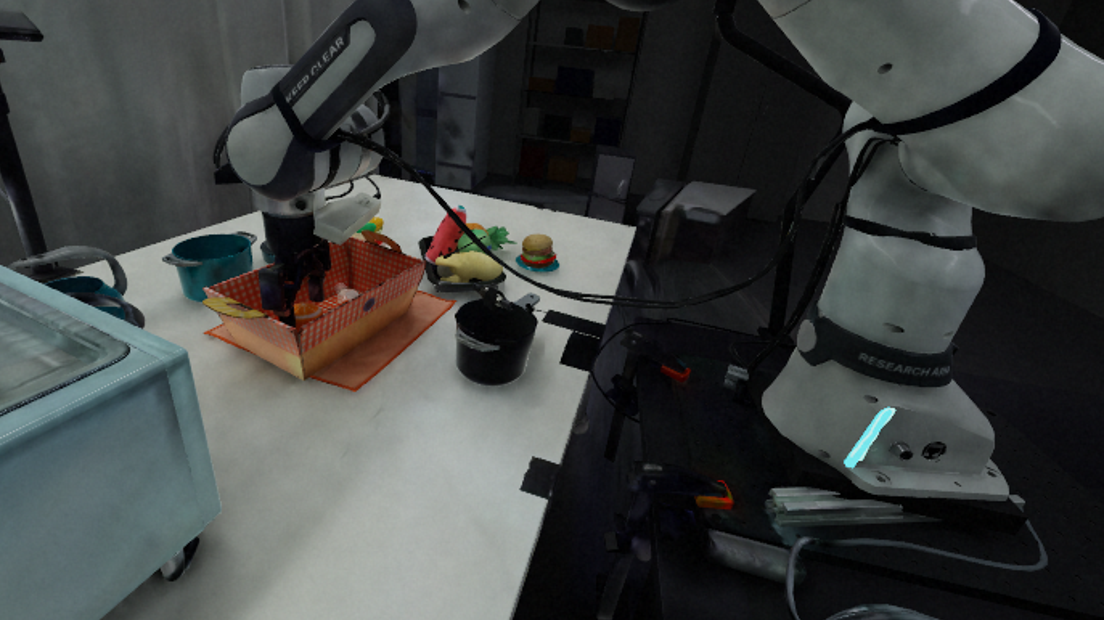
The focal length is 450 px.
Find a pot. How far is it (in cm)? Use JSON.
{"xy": [481, 333], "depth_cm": 71.4}
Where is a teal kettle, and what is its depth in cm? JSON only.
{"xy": [68, 285], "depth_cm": 65.5}
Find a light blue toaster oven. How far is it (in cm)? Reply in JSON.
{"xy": [52, 476], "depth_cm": 27.4}
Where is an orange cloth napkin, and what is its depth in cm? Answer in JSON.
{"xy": [405, 333], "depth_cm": 73.2}
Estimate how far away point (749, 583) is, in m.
0.408
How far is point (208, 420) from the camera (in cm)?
53.5
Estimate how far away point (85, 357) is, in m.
0.328
